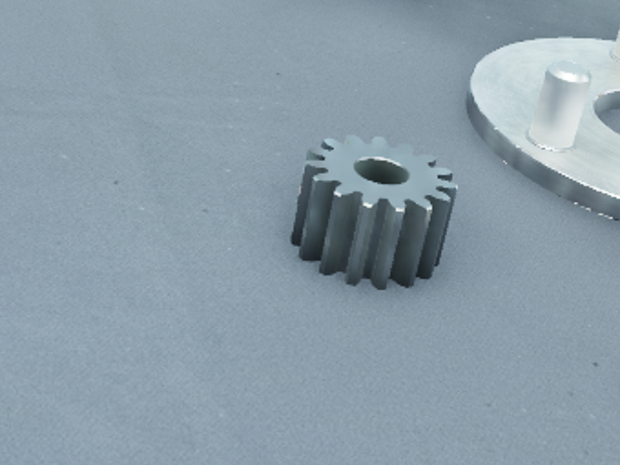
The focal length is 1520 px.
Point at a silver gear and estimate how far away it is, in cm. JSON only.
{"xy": [372, 185], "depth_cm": 40.4}
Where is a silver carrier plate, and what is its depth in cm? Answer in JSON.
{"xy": [558, 128], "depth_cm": 48.1}
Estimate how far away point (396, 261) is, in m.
0.411
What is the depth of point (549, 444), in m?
0.365
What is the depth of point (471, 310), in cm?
40.9
